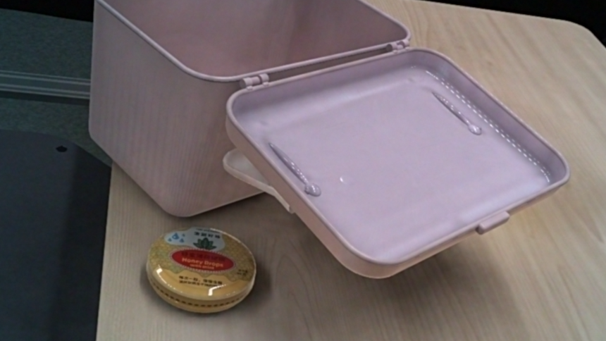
Input: So which is further, pixel <22, 118> or the round gold candy tin at <213, 258>?
Output: I think pixel <22, 118>.
Input: Which is farther away in this picture, the pink storage box at <369, 162> or pixel <17, 340>?
Output: The more distant is pixel <17, 340>.
Input: Which is nearer in depth, pixel <245, 4> or pixel <282, 158>?
Output: Should be pixel <282, 158>.
